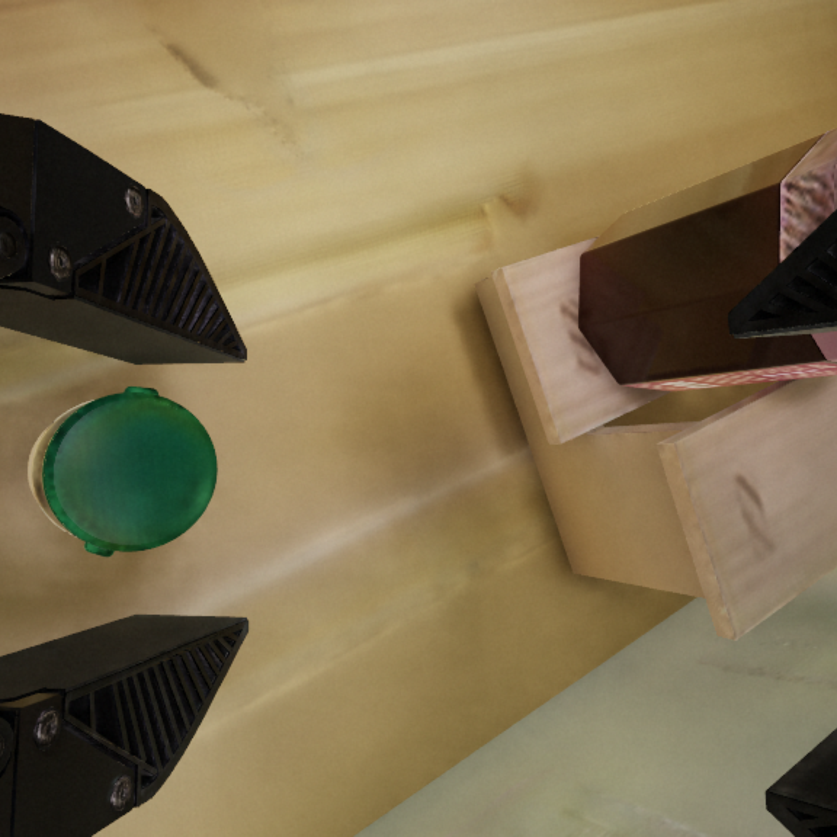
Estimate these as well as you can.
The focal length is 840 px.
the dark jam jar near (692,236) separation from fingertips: 15.8cm
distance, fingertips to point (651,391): 18.3cm
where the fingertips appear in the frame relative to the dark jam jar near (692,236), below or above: below
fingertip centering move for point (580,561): right by 8.3cm / down by 3.2cm
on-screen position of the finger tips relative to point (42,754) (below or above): above
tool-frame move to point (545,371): right by 7.2cm / up by 4.1cm / forward by 11.1cm
